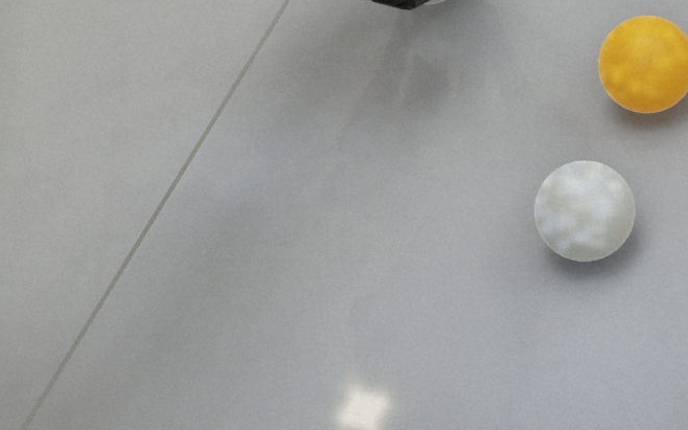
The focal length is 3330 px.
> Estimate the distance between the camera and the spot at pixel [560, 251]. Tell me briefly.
Its depth is about 4 ft.
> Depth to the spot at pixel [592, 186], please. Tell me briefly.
About 4 ft.
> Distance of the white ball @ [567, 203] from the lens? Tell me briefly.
4 ft, roughly.
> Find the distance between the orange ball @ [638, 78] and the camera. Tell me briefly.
The orange ball @ [638, 78] sits about 4 ft away.
